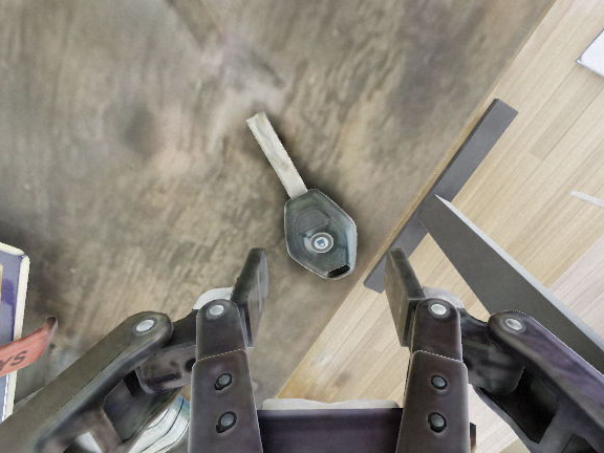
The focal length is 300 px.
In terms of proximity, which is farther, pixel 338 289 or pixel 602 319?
pixel 602 319

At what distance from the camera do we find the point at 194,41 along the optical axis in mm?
124

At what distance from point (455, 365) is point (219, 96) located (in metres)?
0.13

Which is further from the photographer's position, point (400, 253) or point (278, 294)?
point (278, 294)

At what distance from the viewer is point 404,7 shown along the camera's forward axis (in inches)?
4.47

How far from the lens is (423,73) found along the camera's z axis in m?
0.12

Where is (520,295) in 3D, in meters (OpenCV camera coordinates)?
(0.351, 0.109, 0.448)

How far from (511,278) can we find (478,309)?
29.01 inches

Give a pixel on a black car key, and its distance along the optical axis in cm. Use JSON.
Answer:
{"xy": [321, 236], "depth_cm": 14.3}

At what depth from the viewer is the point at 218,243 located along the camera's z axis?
163 millimetres

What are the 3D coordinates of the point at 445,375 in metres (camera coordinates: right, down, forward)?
(0.030, 0.031, 0.060)

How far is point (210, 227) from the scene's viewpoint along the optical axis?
0.16 metres

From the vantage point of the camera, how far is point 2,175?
0.15 metres

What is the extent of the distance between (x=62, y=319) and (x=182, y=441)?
0.11 metres

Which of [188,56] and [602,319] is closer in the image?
[188,56]

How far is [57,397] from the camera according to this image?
0.223 feet

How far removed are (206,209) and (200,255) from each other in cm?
2.8

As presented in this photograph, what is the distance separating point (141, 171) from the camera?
0.15 meters
